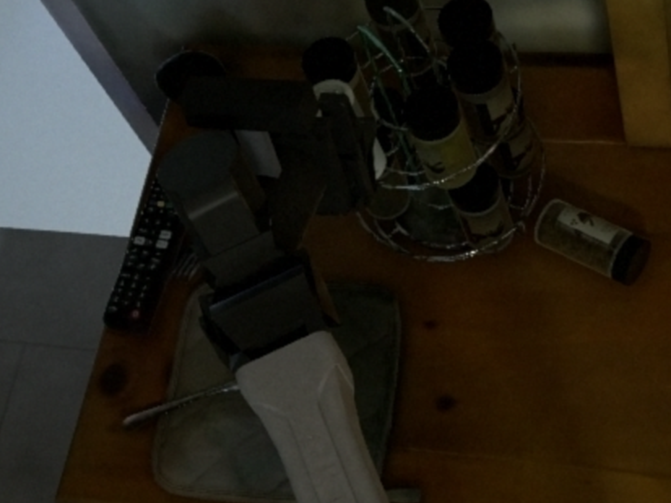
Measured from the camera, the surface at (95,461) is 1.32 m away.
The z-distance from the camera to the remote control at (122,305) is 1.36 m.
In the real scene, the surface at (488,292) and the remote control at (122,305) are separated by 0.34 m, point to point.
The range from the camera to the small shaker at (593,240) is 1.25 m.
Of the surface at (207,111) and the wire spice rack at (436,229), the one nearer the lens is the surface at (207,111).
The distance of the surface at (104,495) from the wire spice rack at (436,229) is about 0.38 m.
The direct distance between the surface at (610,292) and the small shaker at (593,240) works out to 0.05 m.
